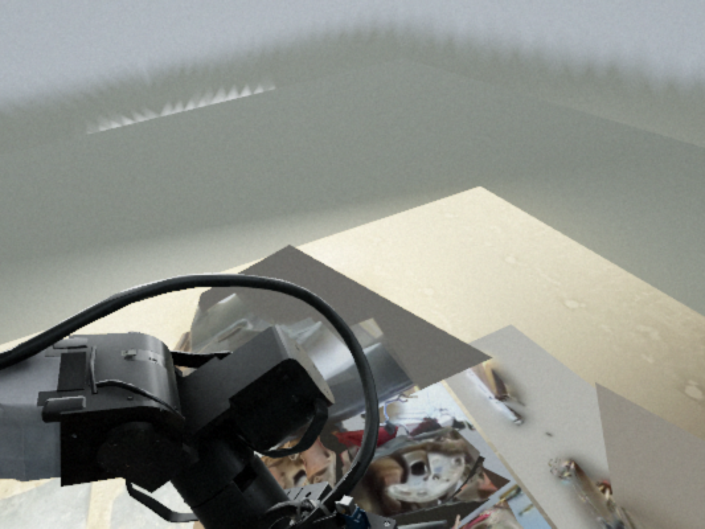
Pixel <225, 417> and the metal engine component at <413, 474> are 0.289 meters apart.
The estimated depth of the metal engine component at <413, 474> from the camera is 0.505 meters.
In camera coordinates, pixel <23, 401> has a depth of 0.231 meters.
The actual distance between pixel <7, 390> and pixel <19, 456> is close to 0.035 meters.
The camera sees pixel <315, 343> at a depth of 0.628 meters.
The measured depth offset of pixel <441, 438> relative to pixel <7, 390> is 0.295 meters.
